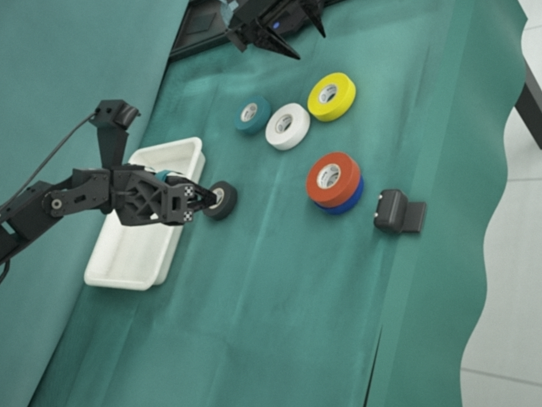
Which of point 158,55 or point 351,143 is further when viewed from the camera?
point 158,55

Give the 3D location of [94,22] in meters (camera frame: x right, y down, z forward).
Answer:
(-0.385, -0.395, 1.162)

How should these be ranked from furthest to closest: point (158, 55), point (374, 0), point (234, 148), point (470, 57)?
1. point (158, 55)
2. point (234, 148)
3. point (374, 0)
4. point (470, 57)

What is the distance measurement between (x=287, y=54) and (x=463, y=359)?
0.886m

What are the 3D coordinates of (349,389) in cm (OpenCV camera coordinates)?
(8.9, 21.0, 60.0)

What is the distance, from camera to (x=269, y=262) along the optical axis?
30.30 inches

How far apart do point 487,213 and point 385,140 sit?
0.621 feet

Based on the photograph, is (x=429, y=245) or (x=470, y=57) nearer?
(x=429, y=245)

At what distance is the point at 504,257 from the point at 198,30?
92.6 cm

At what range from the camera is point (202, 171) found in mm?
988

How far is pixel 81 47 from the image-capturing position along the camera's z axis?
3.728 ft

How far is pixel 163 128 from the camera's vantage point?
45.71 inches

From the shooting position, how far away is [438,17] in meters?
0.766

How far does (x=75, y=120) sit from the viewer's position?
3.679 ft

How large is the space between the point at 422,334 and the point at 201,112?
65.0 centimetres

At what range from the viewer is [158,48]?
1.257 metres

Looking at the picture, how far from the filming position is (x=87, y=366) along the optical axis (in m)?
0.951
